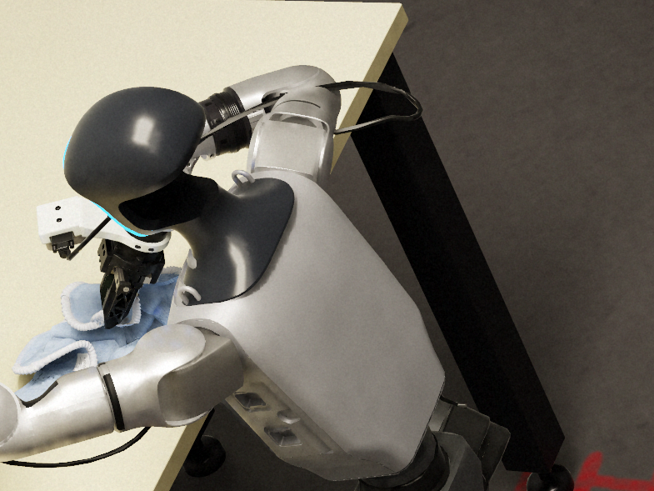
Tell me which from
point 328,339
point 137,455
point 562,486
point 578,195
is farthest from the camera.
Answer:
point 578,195

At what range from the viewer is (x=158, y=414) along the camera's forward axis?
3.96 metres

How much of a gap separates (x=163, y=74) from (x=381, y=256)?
90.7cm

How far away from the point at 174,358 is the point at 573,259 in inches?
61.85

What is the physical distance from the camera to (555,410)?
526.9 cm

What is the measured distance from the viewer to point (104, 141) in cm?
391.5

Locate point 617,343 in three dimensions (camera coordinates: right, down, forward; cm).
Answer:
(36.5, 12.2, 531.5)

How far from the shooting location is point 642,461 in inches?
203.04

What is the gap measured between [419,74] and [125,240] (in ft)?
5.10

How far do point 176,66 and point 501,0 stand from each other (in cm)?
120.9

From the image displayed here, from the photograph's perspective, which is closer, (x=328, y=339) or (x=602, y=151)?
(x=328, y=339)

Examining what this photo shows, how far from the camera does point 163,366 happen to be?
3.94 metres

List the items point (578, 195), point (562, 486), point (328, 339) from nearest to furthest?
point (328, 339), point (562, 486), point (578, 195)

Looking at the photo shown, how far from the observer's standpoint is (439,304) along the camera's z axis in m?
4.93

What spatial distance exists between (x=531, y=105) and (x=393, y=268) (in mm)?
316

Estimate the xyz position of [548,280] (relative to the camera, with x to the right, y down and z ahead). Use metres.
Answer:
(0.284, 0.045, 5.437)

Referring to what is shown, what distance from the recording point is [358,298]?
4084mm

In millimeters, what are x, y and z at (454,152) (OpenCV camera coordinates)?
(171, -124, 5672)

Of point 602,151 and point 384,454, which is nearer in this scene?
point 384,454

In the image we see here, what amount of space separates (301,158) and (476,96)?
5.441ft

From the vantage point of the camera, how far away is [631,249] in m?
5.42

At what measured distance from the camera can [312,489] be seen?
5316mm

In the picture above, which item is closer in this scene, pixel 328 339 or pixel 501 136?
pixel 328 339
